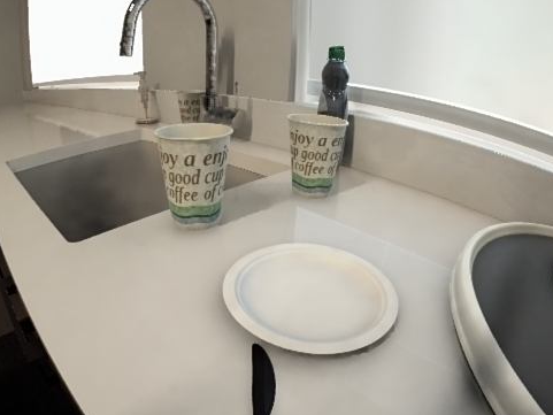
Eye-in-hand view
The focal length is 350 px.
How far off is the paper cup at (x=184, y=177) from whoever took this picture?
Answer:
Approximately 14.1 inches
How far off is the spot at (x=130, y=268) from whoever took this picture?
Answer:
Approximately 12.4 inches
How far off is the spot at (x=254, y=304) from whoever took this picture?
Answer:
Approximately 11.0 inches
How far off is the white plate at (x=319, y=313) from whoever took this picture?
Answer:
Approximately 10.9 inches
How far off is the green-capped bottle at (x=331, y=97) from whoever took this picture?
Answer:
Approximately 22.7 inches
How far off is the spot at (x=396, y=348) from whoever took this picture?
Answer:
Approximately 9.5 inches
